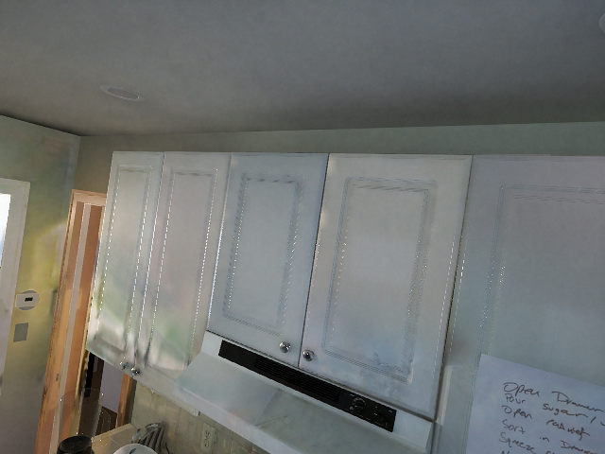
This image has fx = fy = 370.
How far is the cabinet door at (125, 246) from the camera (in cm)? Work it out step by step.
Actual size ≈ 90.2 cm
Edge pixels: (108, 363), (139, 151)
Apparent size = √((139 - 108)² + (363 - 151)²) = 214 px
Distance from the camera = focal length × actual size / apparent size = 370 × 90.2 / 214 = 156.0 cm
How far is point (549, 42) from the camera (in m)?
0.66
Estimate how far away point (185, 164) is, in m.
1.39
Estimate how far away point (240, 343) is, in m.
1.17
